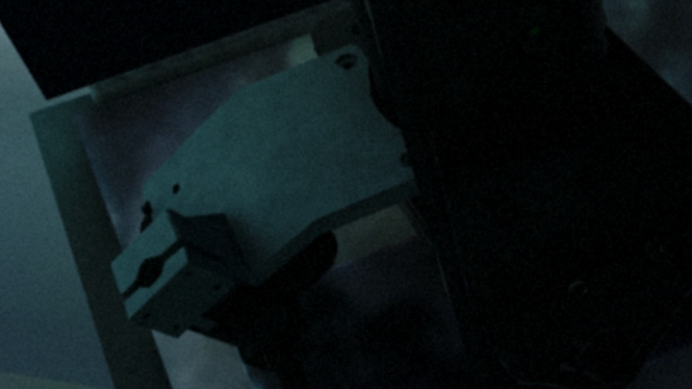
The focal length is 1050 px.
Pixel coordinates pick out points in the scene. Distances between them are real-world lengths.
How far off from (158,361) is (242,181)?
5.32 inches

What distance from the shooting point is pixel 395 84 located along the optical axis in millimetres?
152

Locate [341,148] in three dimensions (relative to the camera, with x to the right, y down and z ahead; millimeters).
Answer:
(-1, -11, 251)

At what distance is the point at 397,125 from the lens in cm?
25.6

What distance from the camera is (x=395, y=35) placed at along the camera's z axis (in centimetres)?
15.2

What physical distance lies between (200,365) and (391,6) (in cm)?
17.6

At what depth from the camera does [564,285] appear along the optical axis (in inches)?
9.64

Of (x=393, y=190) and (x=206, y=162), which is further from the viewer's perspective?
(x=206, y=162)

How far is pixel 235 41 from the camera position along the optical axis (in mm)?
439

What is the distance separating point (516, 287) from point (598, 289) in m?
0.020

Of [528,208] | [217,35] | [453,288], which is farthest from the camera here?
[217,35]

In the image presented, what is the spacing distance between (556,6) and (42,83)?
10.20 inches

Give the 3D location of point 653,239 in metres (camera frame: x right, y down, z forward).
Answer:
(0.072, 0.011, 0.247)

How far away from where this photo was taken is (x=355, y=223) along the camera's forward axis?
15.16 inches

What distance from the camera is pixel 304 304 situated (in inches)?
13.20

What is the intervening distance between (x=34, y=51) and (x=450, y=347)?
203 millimetres

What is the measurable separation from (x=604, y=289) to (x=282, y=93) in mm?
93

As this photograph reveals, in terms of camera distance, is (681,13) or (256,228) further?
(681,13)

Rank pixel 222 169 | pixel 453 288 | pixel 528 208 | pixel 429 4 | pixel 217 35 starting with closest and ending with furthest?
pixel 453 288 < pixel 429 4 < pixel 528 208 < pixel 222 169 < pixel 217 35

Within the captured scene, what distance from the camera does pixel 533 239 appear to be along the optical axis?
9.08 inches

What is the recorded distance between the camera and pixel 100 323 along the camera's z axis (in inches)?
15.09

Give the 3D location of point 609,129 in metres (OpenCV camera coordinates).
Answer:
(0.062, -0.015, 0.245)

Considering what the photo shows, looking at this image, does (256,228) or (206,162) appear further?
(206,162)
